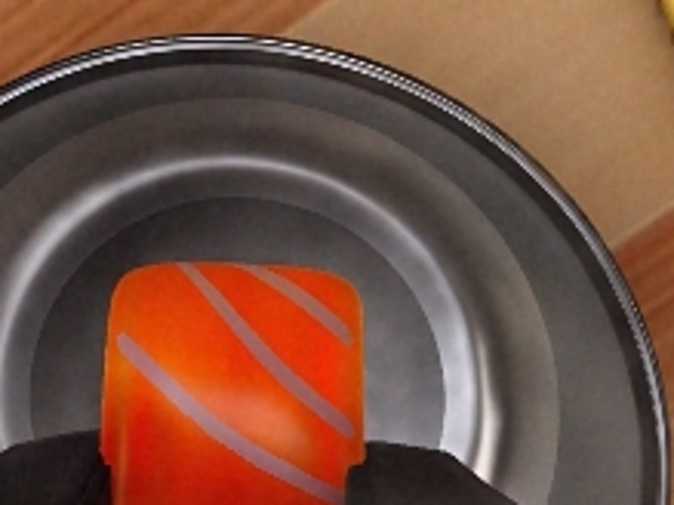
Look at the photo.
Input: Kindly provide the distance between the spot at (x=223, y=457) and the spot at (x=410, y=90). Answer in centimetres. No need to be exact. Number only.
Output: 5
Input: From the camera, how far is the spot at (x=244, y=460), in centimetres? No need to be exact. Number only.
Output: 13
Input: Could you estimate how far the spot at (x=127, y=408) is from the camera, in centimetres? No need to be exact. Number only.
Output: 13
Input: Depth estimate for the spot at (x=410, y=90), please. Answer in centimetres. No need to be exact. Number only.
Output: 15
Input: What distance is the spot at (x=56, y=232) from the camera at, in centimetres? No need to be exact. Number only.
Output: 20
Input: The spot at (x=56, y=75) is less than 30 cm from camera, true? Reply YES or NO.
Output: YES.
